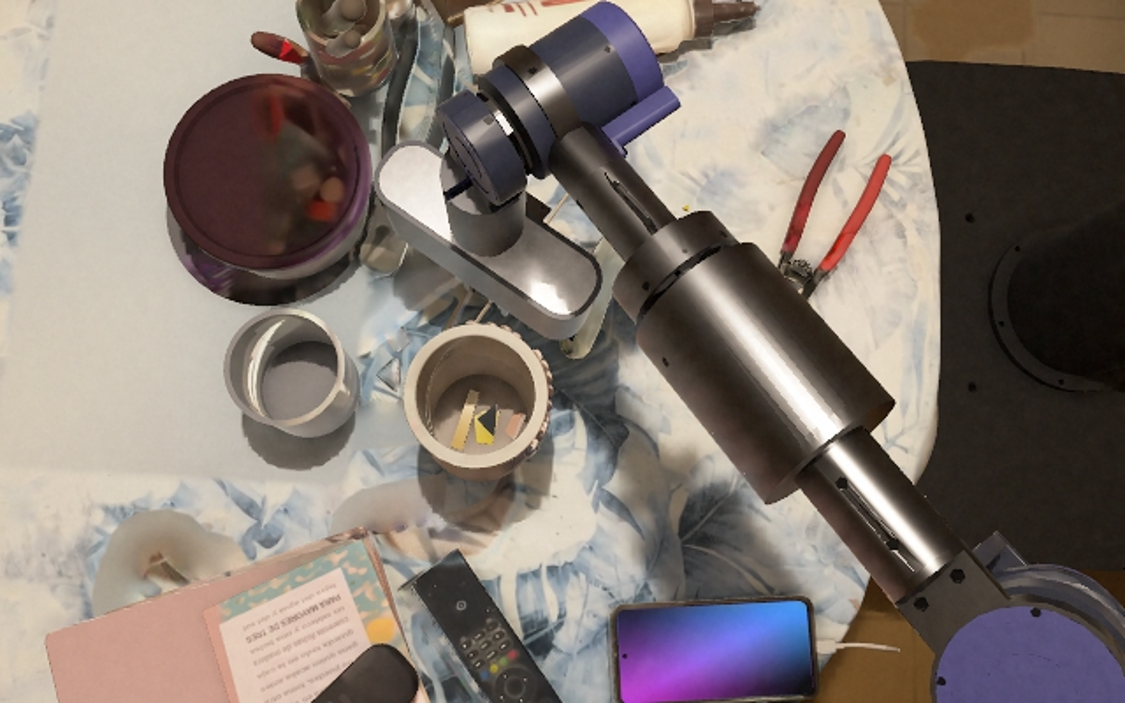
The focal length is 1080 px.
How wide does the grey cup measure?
About 0.078 metres
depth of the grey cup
About 0.822 metres
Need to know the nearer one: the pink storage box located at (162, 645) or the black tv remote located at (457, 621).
The pink storage box
